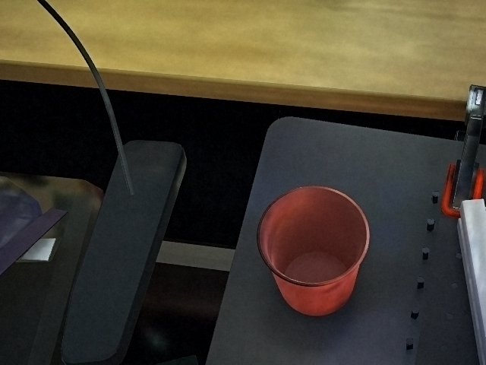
Query: For a two-finger grasp, how wide is the red cup seen at x=301, y=264? In centimetres, please. Digits only.
Result: 7.8
